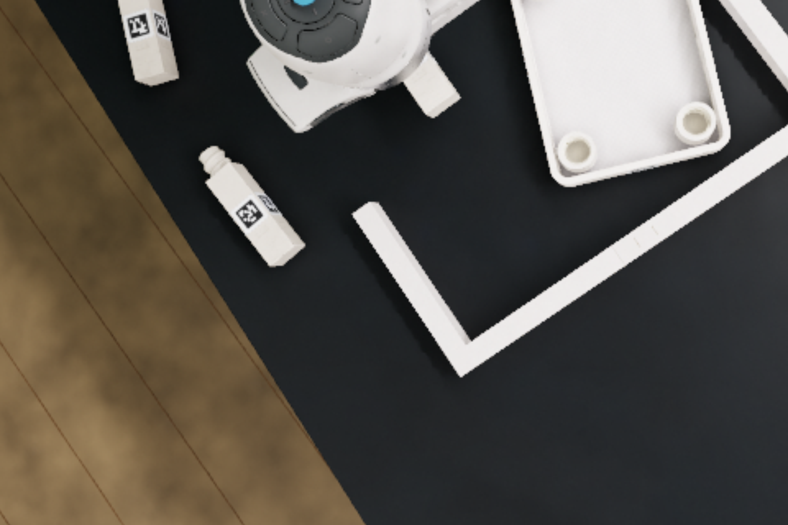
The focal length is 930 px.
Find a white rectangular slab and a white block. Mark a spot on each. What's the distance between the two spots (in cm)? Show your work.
White rectangular slab: pixel (570, 2), depth ≈ 82.0 cm
White block: pixel (150, 33), depth ≈ 86.7 cm
Offset in the image plane ≈ 38.5 cm
Depth offset = 86.7 - 82.0 = 4.7 cm
Straight-line distance = √(offset in the image plane² + depth offset²) = √(38.5² + 4.7²) = 38.8 cm
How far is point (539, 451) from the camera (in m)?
0.82
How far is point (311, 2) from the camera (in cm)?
49.1
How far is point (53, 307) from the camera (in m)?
1.72
